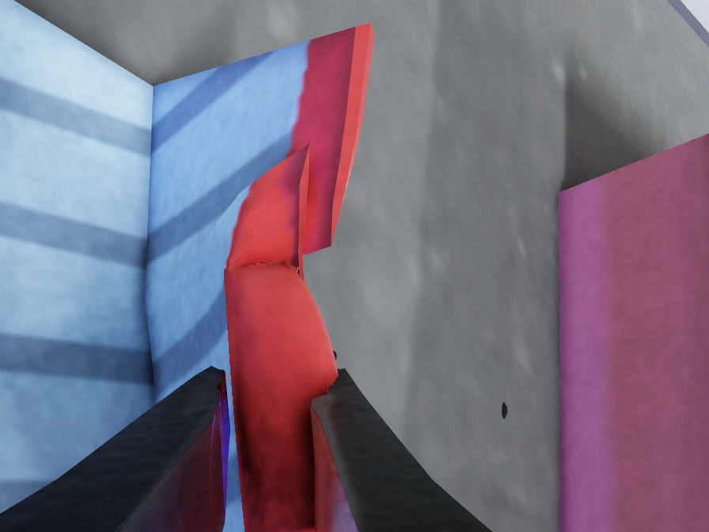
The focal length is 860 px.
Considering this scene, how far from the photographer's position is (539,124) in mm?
334

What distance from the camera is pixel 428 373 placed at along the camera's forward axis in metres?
0.25

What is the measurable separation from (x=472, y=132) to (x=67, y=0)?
0.15m

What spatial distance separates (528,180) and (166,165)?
0.17 metres

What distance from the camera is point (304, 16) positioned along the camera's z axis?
9.95 inches

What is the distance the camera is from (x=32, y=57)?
179 millimetres

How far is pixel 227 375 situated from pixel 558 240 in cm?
20.5

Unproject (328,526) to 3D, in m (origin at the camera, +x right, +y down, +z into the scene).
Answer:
(-0.003, 0.030, 0.098)

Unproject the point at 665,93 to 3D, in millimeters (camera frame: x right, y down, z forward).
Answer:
(156, -87, 435)

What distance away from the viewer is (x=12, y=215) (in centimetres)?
16.6

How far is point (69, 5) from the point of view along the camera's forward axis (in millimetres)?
196

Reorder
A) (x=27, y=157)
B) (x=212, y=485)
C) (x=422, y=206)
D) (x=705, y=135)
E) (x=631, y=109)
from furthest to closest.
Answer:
(x=631, y=109), (x=705, y=135), (x=422, y=206), (x=27, y=157), (x=212, y=485)

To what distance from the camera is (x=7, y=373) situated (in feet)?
0.51

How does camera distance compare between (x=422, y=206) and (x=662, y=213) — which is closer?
(x=422, y=206)

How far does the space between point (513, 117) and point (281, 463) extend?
0.775 ft

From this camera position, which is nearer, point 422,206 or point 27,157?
point 27,157

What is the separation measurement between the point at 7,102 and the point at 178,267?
47mm

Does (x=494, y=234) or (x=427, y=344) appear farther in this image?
(x=494, y=234)

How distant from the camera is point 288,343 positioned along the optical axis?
114 millimetres

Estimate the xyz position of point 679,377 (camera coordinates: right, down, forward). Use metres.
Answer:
(0.098, 0.034, 0.261)

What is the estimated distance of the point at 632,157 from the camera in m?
0.39

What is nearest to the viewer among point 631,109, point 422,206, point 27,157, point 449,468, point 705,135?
point 27,157

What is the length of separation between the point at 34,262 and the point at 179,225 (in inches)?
1.12
